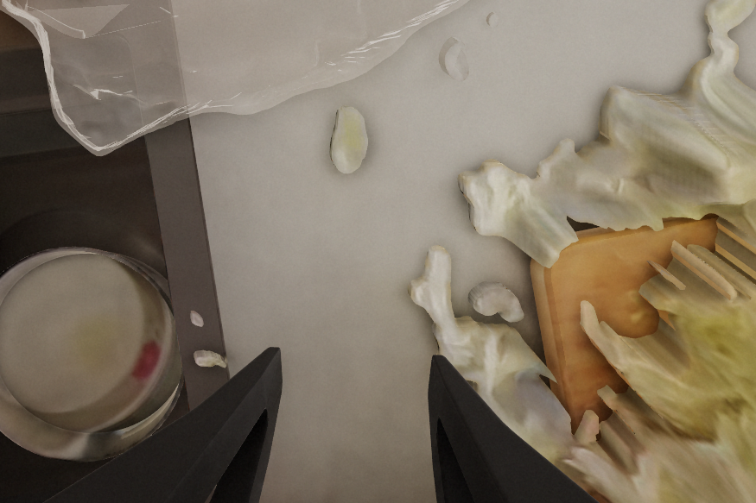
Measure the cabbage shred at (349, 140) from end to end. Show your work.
True size ≈ 3.0 cm
Opposite edges: (343, 173), (355, 109)
Size in pixels = √((355 - 343)² + (173 - 109)²) = 65 px
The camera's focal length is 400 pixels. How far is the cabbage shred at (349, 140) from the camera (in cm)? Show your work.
Distance = focal length · true size / size in pixels = 400 · 3.0 / 65 = 18.5 cm
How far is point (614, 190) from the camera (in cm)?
18.2
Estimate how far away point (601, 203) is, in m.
0.185
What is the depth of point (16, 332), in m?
0.345
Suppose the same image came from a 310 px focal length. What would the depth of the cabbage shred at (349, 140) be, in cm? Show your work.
Distance = focal length · true size / size in pixels = 310 · 3.0 / 65 = 14.3 cm
